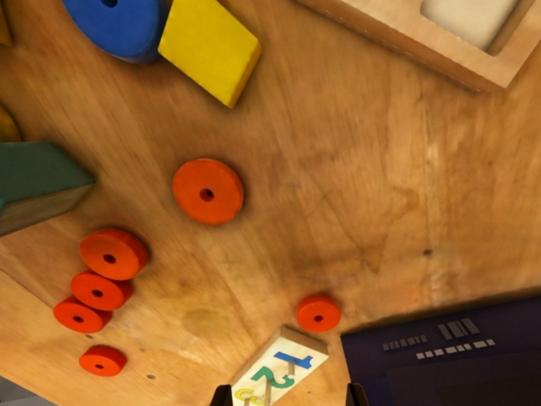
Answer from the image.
Question: Camera view: the yellow block seen at (x=205, y=36) left or right of the gripper?
A: right
B: left
Answer: B

Question: Relative to the gripper's current aim, how far over and up or down is the red disc seen at (x=87, y=280)?
A: left: 144 millimetres and up: 37 millimetres
B: right: 144 millimetres and up: 37 millimetres
C: right: 144 millimetres and down: 37 millimetres
D: left: 144 millimetres and down: 37 millimetres
Answer: A

Question: Can you tell which is nearer the fingertips, the orange disc seen at (x=313, y=318) or the surface at (x=188, y=127)?
A: the surface at (x=188, y=127)
B: the orange disc seen at (x=313, y=318)
Answer: B

